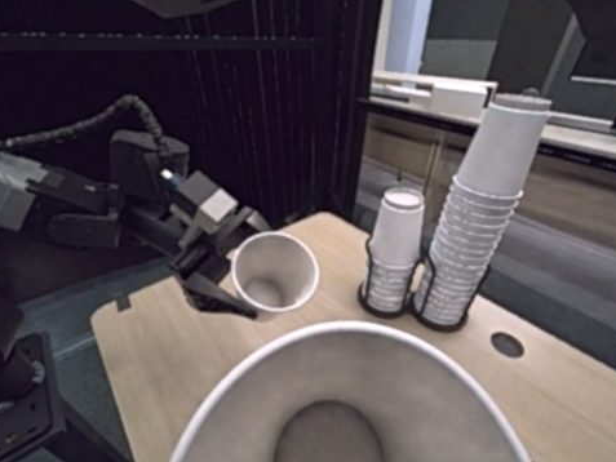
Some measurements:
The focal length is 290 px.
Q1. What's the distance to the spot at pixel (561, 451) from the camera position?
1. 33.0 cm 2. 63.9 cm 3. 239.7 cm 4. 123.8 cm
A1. 1

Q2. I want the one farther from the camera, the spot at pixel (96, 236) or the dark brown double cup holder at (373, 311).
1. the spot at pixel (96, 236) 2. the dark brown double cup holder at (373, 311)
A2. 2

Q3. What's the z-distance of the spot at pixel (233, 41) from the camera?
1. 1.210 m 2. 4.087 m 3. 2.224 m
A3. 1

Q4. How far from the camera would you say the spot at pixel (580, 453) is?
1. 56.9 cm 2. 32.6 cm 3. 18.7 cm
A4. 2

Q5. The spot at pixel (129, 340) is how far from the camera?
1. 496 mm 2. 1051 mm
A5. 1

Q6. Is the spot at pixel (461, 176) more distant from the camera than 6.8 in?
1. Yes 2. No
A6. 1

